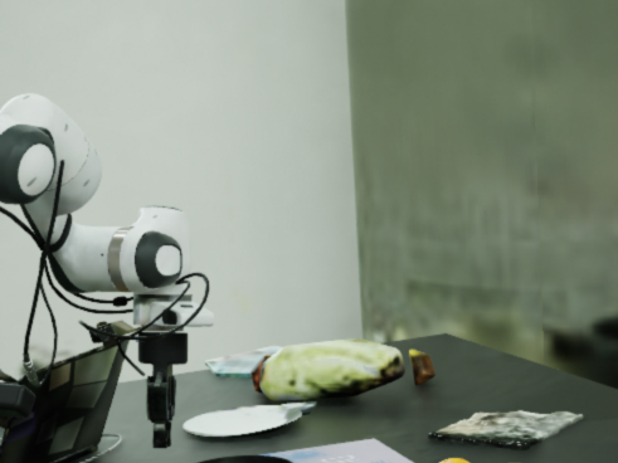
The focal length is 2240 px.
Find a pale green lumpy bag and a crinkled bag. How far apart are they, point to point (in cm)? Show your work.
Pale green lumpy bag: pixel (317, 362), depth ≈ 402.6 cm
Crinkled bag: pixel (504, 433), depth ≈ 372.8 cm
Gap across the image ≈ 33.9 cm
Depth gap = 402.6 − 372.8 = 29.8 cm
Distance = √(gap across the image² + depth gap²) = √(33.9² + 29.8²) = 45.1 cm
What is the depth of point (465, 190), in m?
4.98
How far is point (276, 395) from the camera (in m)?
4.06
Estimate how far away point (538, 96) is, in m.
4.85
